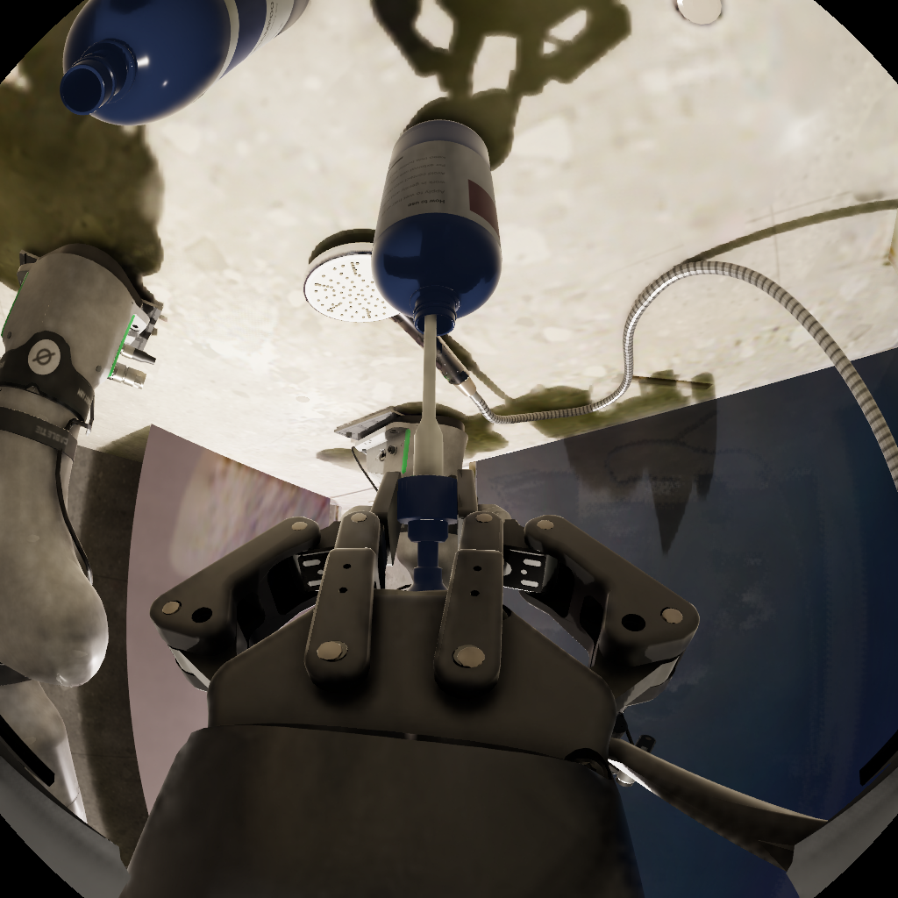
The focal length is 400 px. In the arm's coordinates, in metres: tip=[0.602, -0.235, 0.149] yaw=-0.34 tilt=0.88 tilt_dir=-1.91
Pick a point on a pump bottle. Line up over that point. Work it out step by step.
Pump bottle: at (459, 273)
Where the gripper would land: (438, 165)
Offset right in the picture ≈ 0.013 m
Offset up in the picture ≈ 0.023 m (as if seen from straight overhead; perspective puts the point's pixel below the landing spot)
Picture right, in the arm's axes = (cos(yaw), sin(yaw)) = (cos(-0.34), sin(-0.34)) = (0.943, -0.333)
Picture up, in the arm's axes = (-sin(yaw), cos(yaw)) = (0.333, 0.943)
Move = offset right · picture right + offset up · picture up = 0.013 · (0.943, -0.333) + 0.023 · (0.333, 0.943) = (0.020, 0.017) m
Goal = tip + move = (0.602, -0.235) + (0.020, 0.017) = (0.622, -0.218) m
Distance to move = √(0.020² + 0.017²) = 0.026 m
Lined up before the move (within 0.02 m)? 0.026 ≥ 0.02, so no
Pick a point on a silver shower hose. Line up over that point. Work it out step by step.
Silver shower hose: at (666, 279)
Where the gripper would land: (438, 165)
Offset right in the picture ≈ 0.226 m
Offset up in the picture ≈ -0.103 m
Picture right, in the arm's axes = (cos(yaw), sin(yaw)) = (cos(-0.34), sin(-0.34)) = (0.943, -0.333)
Picture up, in the arm's axes = (-sin(yaw), cos(yaw)) = (0.333, 0.943)
Move = offset right · picture right + offset up · picture up = 0.226 · (0.943, -0.333) + (-0.103) · (0.333, 0.943) = (0.179, -0.172) m
Goal = tip + move = (0.602, -0.235) + (0.179, -0.172) = (0.781, -0.407) m
Distance to move = √(0.179² + (-0.172)²) = 0.248 m
Lined up before the move (within 0.02 m)? 0.248 ≥ 0.02, so no
